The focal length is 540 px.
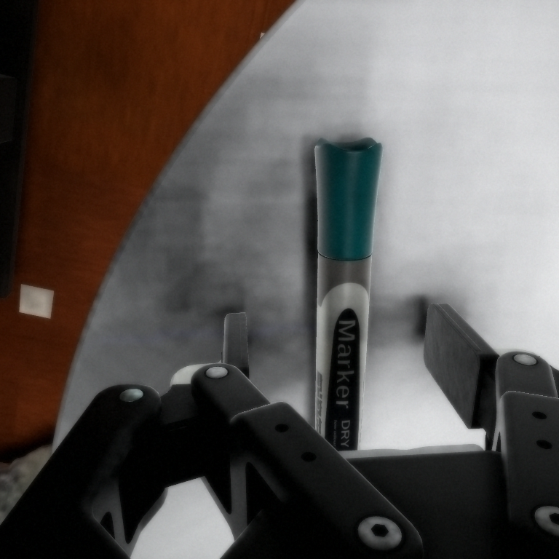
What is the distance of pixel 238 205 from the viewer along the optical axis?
16.3cm

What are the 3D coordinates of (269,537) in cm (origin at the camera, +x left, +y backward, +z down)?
(0.1, -8.1, 3.9)

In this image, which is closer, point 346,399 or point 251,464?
point 251,464

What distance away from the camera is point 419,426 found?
0.20 metres

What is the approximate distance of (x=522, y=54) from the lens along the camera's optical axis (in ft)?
0.51

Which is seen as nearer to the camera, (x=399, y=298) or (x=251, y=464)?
(x=251, y=464)

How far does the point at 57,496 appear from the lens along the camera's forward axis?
0.283 feet

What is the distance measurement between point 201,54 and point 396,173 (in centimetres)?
73.9

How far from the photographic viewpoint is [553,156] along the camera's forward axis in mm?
166

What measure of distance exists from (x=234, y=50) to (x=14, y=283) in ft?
1.74

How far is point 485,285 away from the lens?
17.9 centimetres

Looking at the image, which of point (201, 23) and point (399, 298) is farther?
point (201, 23)

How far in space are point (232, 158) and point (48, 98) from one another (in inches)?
30.76

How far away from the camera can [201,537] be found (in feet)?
0.68

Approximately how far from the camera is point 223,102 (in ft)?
0.50

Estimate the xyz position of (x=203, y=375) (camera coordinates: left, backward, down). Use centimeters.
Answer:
(1.7, -12.0, 2.2)

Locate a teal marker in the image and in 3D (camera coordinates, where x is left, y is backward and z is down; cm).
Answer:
(342, 426), at (-2.0, -17.4, 4.8)

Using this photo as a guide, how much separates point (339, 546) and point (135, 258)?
4.56 inches
